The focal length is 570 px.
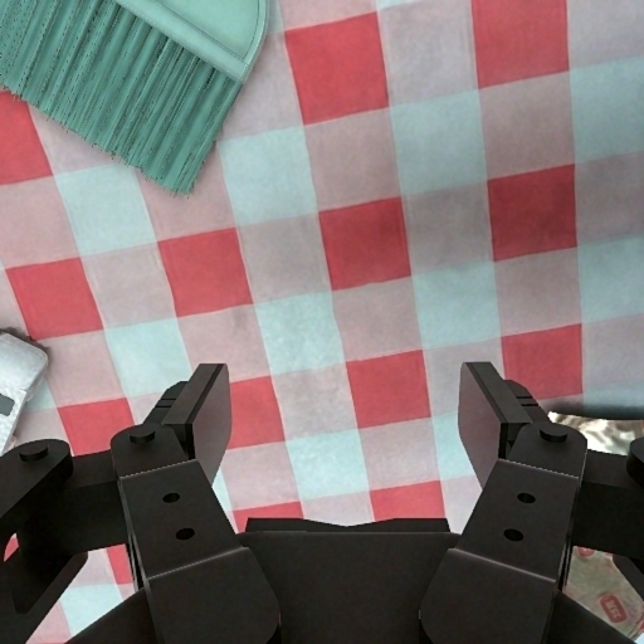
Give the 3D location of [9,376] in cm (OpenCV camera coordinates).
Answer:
(-15.9, 2.8, 29.1)

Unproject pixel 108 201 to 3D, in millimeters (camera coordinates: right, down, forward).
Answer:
(-104, -59, 279)

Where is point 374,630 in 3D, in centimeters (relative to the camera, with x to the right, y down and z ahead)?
(0.6, 3.6, 6.8)

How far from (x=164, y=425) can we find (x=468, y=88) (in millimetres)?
215

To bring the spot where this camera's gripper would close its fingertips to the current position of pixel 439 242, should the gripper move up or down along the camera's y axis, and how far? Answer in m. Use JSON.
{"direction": "up", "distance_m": 0.059}

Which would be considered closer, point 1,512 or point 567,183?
point 1,512

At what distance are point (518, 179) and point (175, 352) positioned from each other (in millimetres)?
193

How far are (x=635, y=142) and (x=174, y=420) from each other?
0.248 metres

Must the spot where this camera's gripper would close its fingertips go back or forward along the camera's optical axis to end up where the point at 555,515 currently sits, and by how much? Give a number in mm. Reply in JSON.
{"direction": "back", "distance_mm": 76}

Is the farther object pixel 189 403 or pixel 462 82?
pixel 462 82

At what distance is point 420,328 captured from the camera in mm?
296

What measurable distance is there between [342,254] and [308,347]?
0.053 m

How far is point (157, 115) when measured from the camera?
258mm

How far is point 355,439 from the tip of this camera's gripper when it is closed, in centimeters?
17.1

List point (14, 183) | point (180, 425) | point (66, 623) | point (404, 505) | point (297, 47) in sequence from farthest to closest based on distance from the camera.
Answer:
1. point (66, 623)
2. point (404, 505)
3. point (14, 183)
4. point (297, 47)
5. point (180, 425)

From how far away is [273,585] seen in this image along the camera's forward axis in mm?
75

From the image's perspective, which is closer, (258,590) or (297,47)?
(258,590)

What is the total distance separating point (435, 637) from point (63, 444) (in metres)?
0.080

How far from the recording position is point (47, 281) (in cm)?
29.3

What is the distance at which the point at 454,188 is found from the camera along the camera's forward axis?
0.270m

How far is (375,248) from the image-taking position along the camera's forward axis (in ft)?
0.927

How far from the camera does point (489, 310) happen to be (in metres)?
0.292

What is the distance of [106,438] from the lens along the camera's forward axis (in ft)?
1.058

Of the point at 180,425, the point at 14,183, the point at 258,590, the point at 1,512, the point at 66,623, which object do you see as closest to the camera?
the point at 258,590

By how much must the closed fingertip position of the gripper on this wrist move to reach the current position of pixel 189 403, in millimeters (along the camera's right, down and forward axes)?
(-35, -2, -27)

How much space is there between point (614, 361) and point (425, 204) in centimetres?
13.2

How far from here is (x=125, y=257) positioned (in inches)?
11.33
